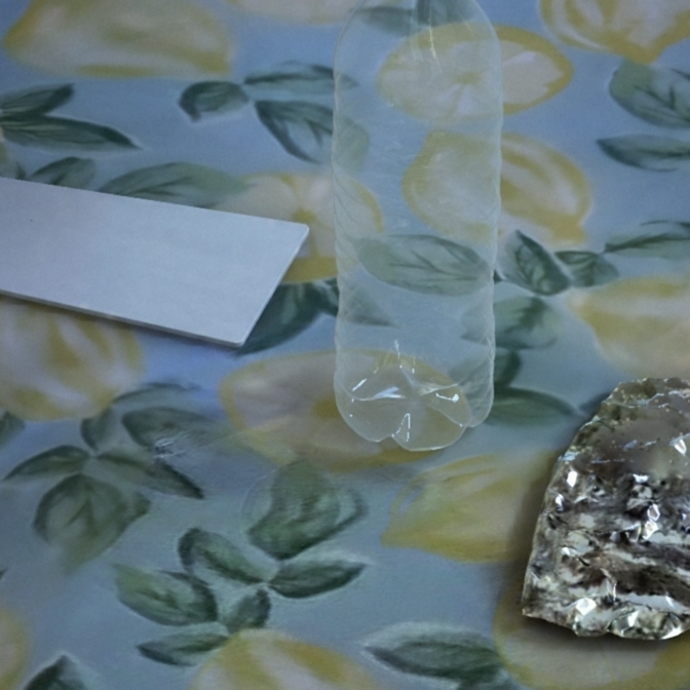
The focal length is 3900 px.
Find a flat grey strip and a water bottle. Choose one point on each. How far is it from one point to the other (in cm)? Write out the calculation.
Flat grey strip: pixel (164, 257), depth ≈ 146.1 cm
Water bottle: pixel (424, 277), depth ≈ 132.2 cm
Offset across the image ≈ 9.6 cm
Depth offset = 146.1 − 132.2 = 13.9 cm
Distance = √(offset across the image² + depth offset²) = √(9.6² + 13.9²) = 16.9 cm
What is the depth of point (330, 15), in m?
1.598
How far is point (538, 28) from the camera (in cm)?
159.1
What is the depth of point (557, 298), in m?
1.447
